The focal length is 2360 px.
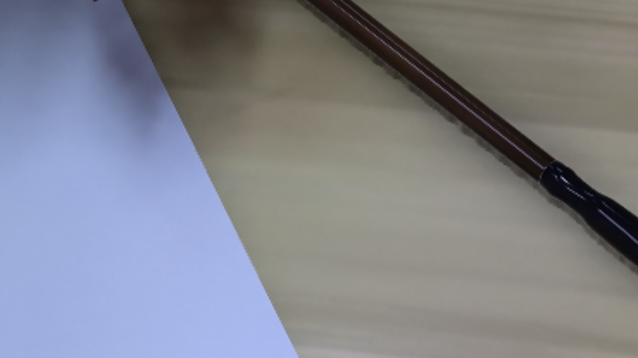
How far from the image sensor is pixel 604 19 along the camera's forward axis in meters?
0.641

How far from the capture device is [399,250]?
599mm

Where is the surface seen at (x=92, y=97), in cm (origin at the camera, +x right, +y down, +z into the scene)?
(-6.0, -2.2, 62.9)

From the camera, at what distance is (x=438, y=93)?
61.8 cm

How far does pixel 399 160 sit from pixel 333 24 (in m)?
0.049

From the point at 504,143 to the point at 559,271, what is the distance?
0.037 m

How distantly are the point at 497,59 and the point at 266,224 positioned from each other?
3.17 inches

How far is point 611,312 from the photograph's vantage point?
58.6cm

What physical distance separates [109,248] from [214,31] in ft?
0.251

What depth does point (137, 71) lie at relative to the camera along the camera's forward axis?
0.633 metres

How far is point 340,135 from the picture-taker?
62.2cm

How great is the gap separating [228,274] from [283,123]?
0.051 metres

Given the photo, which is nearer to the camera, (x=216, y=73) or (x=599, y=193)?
(x=599, y=193)

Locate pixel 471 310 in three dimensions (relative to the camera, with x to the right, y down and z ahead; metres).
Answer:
(0.038, 0.033, 0.588)

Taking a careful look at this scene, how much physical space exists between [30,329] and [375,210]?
93 millimetres

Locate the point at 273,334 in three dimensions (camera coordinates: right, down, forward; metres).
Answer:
(-0.011, 0.039, 0.583)

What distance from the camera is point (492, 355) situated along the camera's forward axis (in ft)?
1.902

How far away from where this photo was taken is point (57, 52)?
2.094ft

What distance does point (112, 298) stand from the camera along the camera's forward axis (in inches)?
23.30
